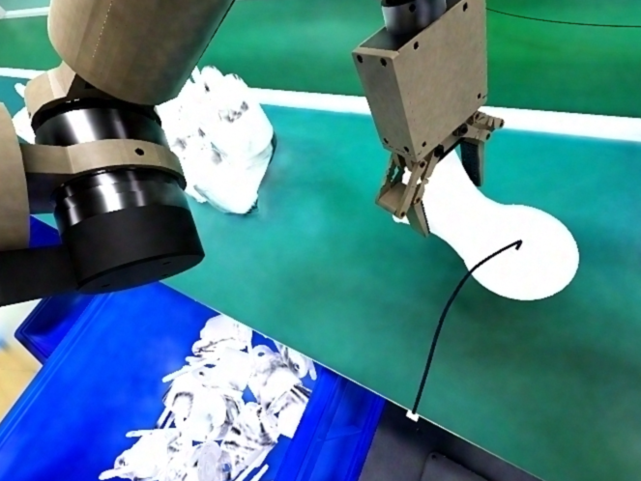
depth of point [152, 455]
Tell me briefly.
Roughly 77.2 cm.
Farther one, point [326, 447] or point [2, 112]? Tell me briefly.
Looks like point [326, 447].
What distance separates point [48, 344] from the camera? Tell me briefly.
The camera is 115.4 cm from point [48, 344].
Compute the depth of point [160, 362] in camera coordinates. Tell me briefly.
It's about 76.7 cm away.
